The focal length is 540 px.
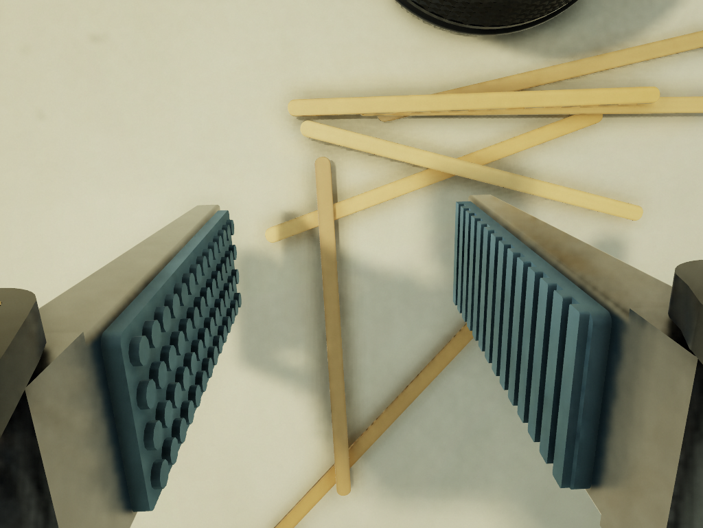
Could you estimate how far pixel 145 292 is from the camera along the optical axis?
0.065m

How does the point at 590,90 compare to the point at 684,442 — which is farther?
the point at 590,90

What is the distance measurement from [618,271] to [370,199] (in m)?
0.108

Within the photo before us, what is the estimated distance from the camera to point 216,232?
98mm

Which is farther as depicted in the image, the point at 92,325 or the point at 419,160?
the point at 419,160

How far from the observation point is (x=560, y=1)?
0.145 meters

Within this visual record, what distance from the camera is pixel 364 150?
0.526ft

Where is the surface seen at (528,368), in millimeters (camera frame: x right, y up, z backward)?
(23, -14, -71)

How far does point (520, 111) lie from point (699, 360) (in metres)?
0.135

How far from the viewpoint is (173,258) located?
7.8 cm

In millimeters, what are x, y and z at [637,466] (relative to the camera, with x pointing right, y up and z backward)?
(27, -19, -51)

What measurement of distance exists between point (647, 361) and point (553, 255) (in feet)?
0.080

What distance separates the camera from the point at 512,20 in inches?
6.02

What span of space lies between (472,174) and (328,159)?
0.144 feet

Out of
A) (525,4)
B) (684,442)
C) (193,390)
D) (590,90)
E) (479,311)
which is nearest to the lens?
(684,442)

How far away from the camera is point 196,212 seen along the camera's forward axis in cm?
10.3

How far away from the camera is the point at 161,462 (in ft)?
0.201
